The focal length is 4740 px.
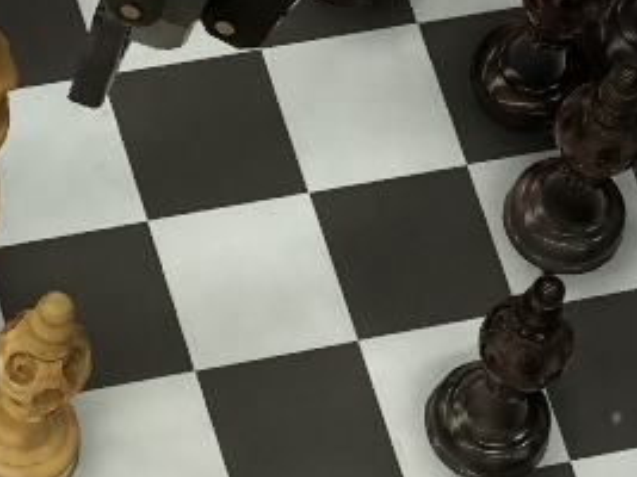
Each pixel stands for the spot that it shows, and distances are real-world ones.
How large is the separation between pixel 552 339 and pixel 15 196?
134 millimetres

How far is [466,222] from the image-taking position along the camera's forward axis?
43.39 inches

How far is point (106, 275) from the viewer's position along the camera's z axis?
3.533ft

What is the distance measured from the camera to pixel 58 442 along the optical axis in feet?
3.414

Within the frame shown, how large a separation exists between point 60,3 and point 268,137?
0.058 metres

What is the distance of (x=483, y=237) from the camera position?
110.1 cm

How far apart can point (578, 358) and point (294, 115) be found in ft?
0.289

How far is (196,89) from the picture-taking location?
1106 millimetres

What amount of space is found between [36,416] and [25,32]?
0.118 metres

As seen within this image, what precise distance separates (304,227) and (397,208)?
23mm

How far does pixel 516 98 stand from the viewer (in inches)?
43.70

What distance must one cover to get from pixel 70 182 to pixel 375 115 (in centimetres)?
7.6

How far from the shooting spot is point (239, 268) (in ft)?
3.558

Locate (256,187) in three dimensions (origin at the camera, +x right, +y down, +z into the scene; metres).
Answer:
(-0.014, -0.012, 1.096)

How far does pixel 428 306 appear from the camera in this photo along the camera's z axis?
1.089 meters

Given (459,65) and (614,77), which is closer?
(614,77)

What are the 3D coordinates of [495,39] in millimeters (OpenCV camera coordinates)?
(42, -47, 1117)

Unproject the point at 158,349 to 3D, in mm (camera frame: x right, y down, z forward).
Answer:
(-36, 25, 1070)

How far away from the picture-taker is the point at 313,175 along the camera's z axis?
110.0 centimetres
